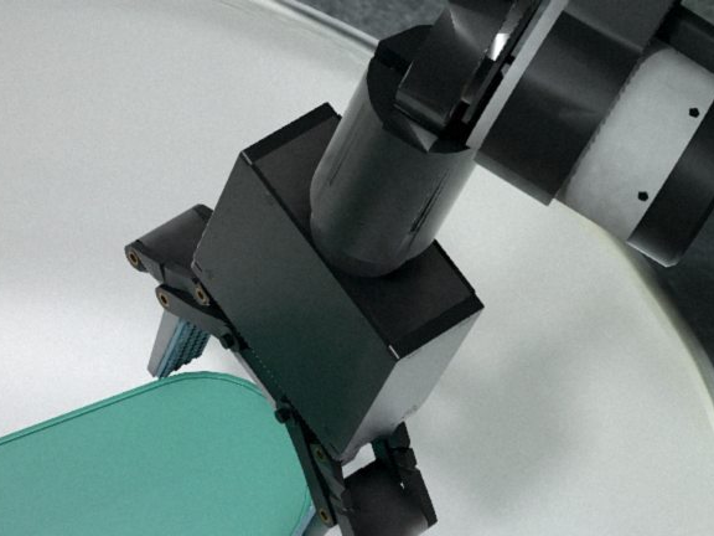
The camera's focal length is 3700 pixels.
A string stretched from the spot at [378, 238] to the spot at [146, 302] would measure one foot.
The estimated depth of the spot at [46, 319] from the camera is five feet.
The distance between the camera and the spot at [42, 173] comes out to five feet.
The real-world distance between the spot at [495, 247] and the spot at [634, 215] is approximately one foot.
